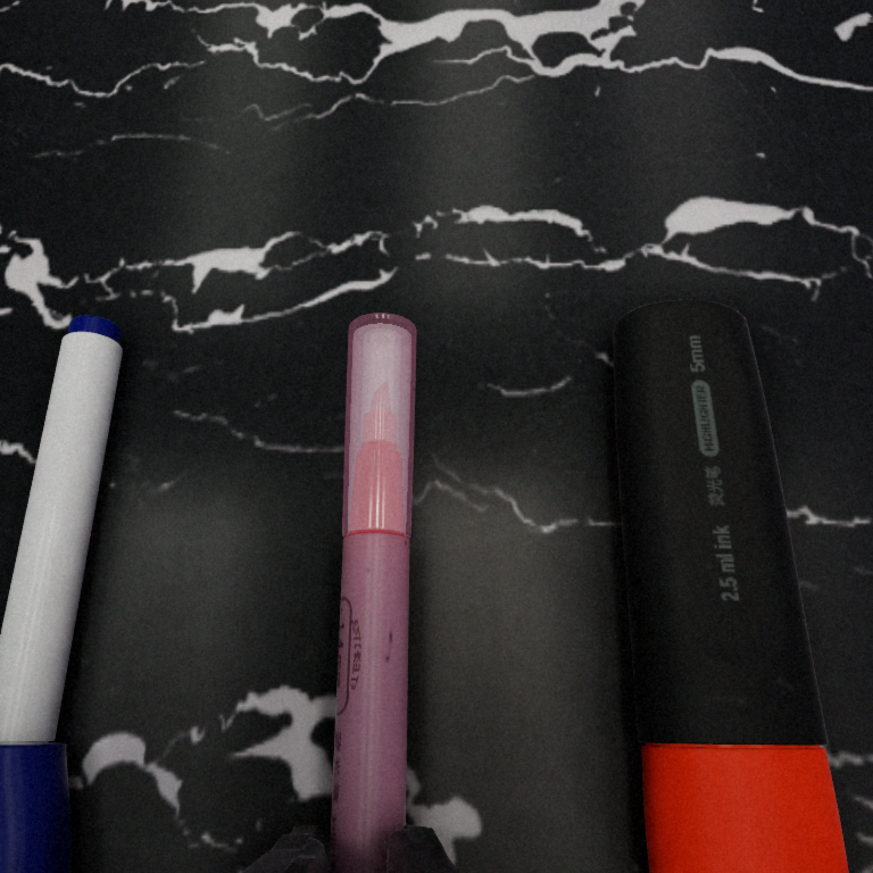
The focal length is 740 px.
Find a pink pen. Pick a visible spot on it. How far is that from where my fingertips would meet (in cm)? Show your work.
Where the fingertips would meet: pixel (366, 809), depth ≈ 10.5 cm
Pink pen: pixel (356, 844), depth ≈ 10.3 cm
Forward = object depth − fingertip depth = 10.3 − 10.5 = -0.2 cm
Right of the fingertips ≈ -0.1 cm
Down from the fingertips ≈ 0.4 cm
Straight-line distance = √(forward² + right² + down²) = √((-0.2)² + (-0.1)² + 0.4²) = 0.5 cm
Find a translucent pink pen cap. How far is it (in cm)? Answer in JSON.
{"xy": [381, 480], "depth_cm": 12.1}
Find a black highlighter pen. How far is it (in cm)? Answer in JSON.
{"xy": [731, 676], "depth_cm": 10.7}
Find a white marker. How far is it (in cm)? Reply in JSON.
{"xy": [51, 505], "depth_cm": 12.1}
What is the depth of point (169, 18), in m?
0.171
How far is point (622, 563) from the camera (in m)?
0.129
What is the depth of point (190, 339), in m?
0.143
